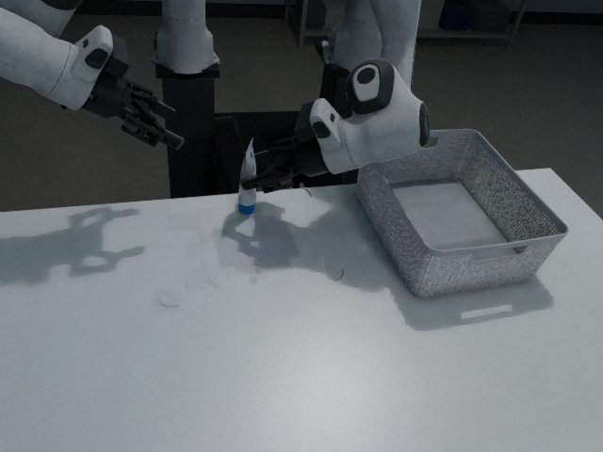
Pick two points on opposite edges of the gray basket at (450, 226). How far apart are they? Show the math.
Actual size ≈ 30.5 cm
Edges: (389, 254), (524, 180)
Size in pixels = √((524 - 389)² + (254 - 180)²) = 154 px
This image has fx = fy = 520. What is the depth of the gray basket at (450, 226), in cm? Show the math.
Depth = focal length · actual size / size in pixels = 520 · 30.5 / 154 = 103.0 cm
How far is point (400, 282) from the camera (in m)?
0.936
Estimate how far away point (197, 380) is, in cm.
74.6
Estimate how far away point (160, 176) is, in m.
2.304
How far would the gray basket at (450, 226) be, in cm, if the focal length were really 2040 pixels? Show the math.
Depth = focal length · actual size / size in pixels = 2040 · 30.5 / 154 = 404.0 cm
